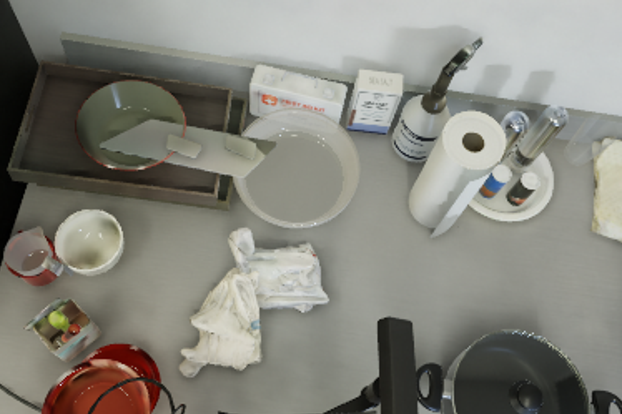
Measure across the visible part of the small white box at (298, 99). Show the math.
Physical size ≈ 19.9 cm
Endpoints: (249, 88), (342, 110)
Apparent size = sqrt((342 - 249)^2 + (110 - 88)^2) = 96 px
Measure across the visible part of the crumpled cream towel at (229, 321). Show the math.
Physical size ≈ 12.9 cm
Endpoints: (189, 323), (259, 320)
Apparent size = sqrt((259 - 189)^2 + (323 - 320)^2) = 70 px
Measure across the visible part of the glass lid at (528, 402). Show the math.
Physical size ≈ 24.9 cm
Endpoints: (452, 402), (590, 402)
Apparent size = 590 - 452 = 138 px
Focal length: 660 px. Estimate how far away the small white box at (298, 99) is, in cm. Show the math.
Distance from the camera = focal length * physical size / apparent size = 660 * 19.9 / 96 = 136.8 cm
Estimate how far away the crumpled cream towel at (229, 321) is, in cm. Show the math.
Distance from the camera = focal length * physical size / apparent size = 660 * 12.9 / 70 = 121.6 cm
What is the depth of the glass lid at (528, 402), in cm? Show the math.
Distance from the camera = focal length * physical size / apparent size = 660 * 24.9 / 138 = 119.1 cm
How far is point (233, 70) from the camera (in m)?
1.436
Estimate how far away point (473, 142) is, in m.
1.211
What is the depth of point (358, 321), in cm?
131.1
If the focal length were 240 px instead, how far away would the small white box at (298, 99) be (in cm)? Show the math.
Distance from the camera = focal length * physical size / apparent size = 240 * 19.9 / 96 = 49.8 cm
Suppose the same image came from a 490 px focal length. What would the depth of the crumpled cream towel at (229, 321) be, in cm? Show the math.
Distance from the camera = focal length * physical size / apparent size = 490 * 12.9 / 70 = 90.3 cm
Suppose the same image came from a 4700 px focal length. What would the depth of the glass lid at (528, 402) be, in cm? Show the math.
Distance from the camera = focal length * physical size / apparent size = 4700 * 24.9 / 138 = 848.0 cm
